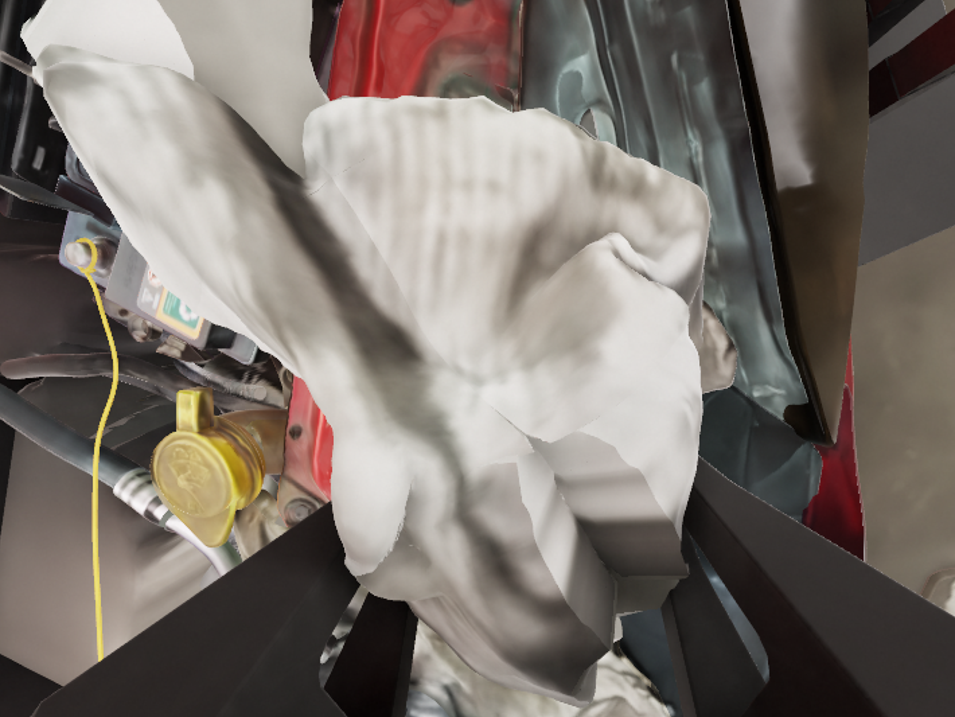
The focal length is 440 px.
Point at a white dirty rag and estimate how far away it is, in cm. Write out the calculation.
Position in the image: (462, 281)
Opposite edges: (29, 53), (688, 497)
Size in the image = sqrt((688 - 29)^2 + (497 - 53)^2) = 795 px
Actual size: about 11.3 cm
Depth = focal length * actual size / size in the image = 440 * 11.3 / 795 = 6.3 cm
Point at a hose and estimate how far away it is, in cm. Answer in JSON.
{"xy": [28, 414], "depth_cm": 38.0}
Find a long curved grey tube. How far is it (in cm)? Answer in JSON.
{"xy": [74, 366], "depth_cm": 34.6}
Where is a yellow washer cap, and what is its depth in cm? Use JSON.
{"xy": [218, 526], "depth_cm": 25.4}
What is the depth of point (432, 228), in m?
0.065
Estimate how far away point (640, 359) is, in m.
0.062
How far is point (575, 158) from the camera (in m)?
0.067
